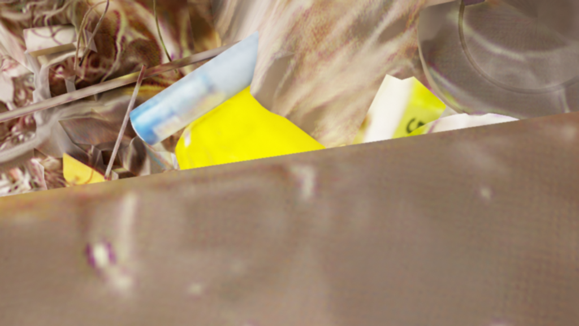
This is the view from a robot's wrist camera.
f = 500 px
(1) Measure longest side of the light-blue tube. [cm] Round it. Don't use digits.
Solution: fourteen centimetres
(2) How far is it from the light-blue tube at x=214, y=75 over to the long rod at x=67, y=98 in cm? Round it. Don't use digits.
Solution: sixteen centimetres
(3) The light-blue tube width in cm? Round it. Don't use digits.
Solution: four centimetres
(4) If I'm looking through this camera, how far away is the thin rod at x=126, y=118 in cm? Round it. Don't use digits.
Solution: fifty-one centimetres
